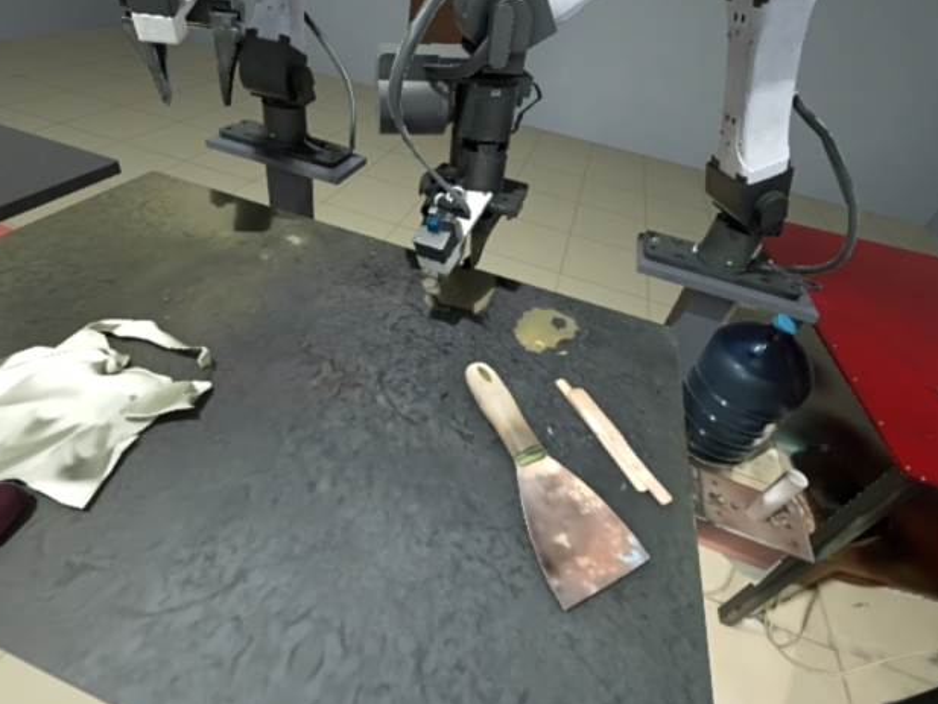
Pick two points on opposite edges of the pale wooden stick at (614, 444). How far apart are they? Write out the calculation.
Physical size ≈ 13.1 cm
Edges: (561, 378), (662, 504)
Size in pixels = √((662 - 561)² + (504 - 378)²) = 161 px
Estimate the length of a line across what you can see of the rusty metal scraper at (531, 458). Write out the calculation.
Physical size ≈ 19.1 cm
Edges: (474, 363), (607, 585)
Size in pixels = √((607 - 474)² + (585 - 363)²) = 259 px
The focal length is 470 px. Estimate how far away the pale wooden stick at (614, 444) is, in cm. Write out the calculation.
Distance from the camera = focal length · physical size / size in pixels = 470 · 13.1 / 161 = 38.2 cm
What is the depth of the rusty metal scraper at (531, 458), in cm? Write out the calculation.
Distance from the camera = focal length · physical size / size in pixels = 470 · 19.1 / 259 = 34.7 cm
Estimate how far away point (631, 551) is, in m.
0.324
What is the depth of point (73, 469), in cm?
31.2
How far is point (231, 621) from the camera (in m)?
0.264
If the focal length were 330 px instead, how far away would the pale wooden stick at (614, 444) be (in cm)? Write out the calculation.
Distance from the camera = focal length · physical size / size in pixels = 330 · 13.1 / 161 = 26.9 cm
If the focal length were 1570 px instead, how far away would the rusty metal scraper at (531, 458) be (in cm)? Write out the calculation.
Distance from the camera = focal length · physical size / size in pixels = 1570 · 19.1 / 259 = 115.8 cm
